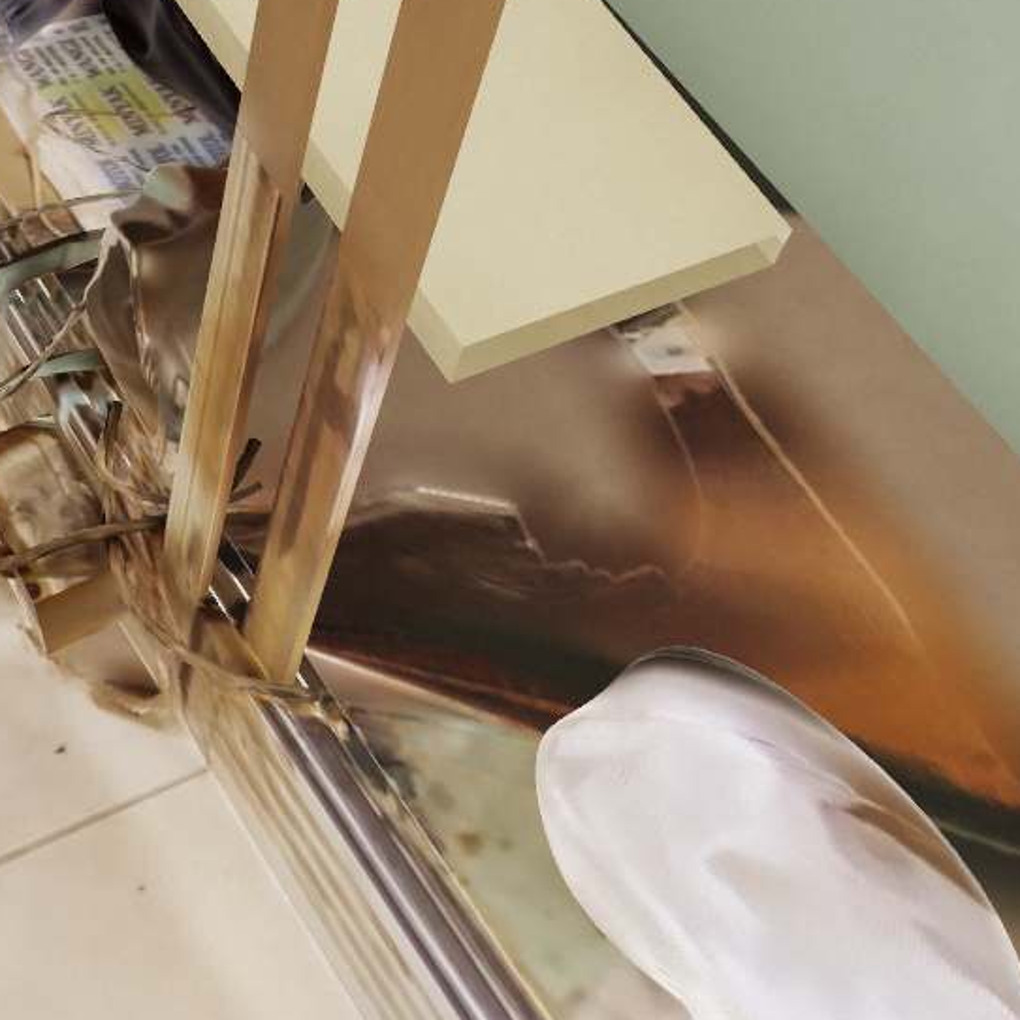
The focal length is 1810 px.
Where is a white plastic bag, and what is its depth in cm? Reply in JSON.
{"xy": [702, 791], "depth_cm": 77.7}
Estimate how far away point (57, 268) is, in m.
0.961
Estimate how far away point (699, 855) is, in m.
0.768
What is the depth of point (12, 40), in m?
1.046
